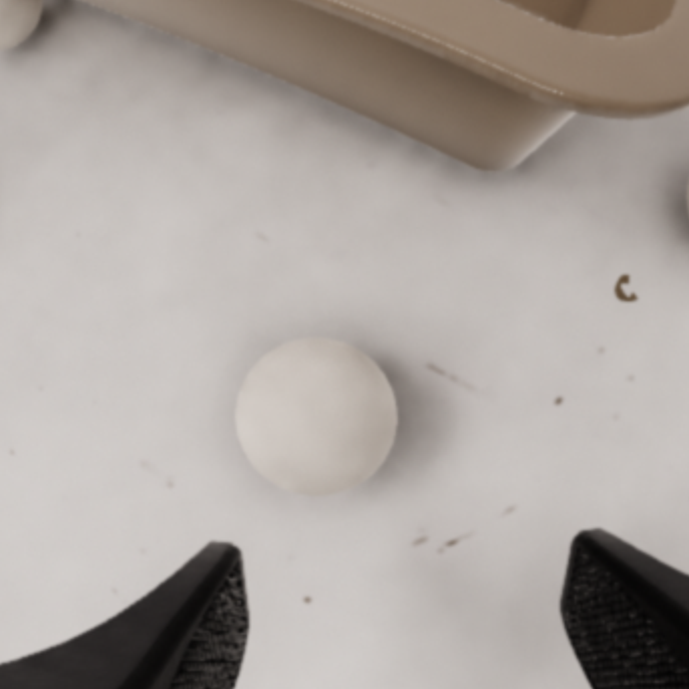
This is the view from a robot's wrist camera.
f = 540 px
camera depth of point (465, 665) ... 14 cm
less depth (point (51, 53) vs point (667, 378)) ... point (667, 378)
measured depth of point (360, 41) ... 12 cm
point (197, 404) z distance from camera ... 16 cm
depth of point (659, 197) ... 17 cm
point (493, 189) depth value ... 17 cm
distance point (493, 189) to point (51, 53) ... 19 cm
